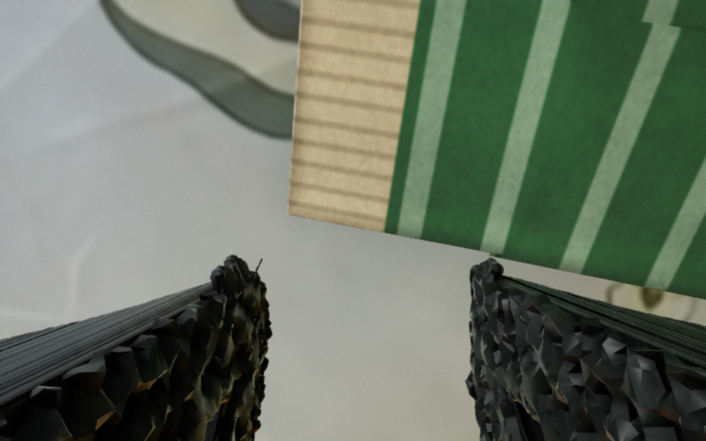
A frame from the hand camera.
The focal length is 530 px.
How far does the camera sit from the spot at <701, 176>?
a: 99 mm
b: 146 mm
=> b
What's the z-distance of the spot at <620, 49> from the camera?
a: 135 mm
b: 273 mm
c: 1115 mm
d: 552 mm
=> a
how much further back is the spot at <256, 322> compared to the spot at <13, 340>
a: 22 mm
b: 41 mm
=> b
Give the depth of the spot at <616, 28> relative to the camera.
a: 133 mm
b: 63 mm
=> a
